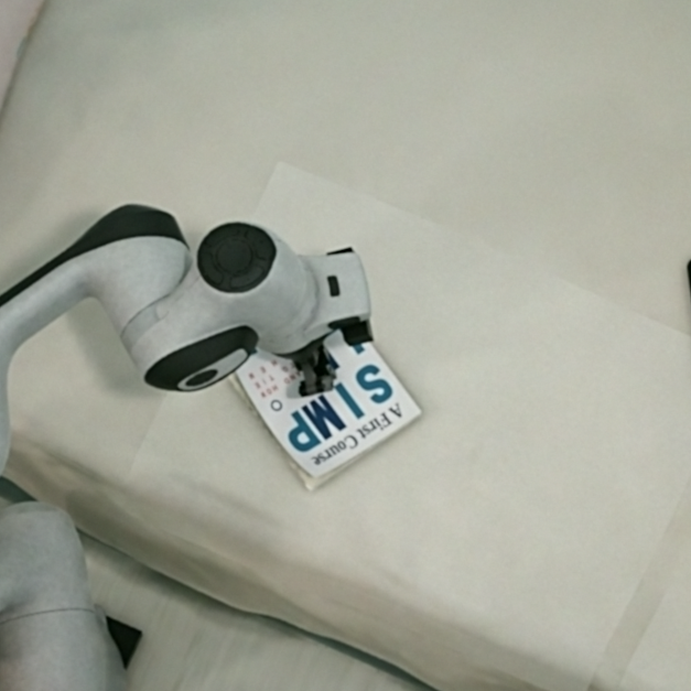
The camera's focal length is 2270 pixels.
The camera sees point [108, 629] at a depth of 2.7 meters.
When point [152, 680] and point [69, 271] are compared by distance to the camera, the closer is point [69, 271].
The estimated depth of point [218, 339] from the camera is 2.0 meters.
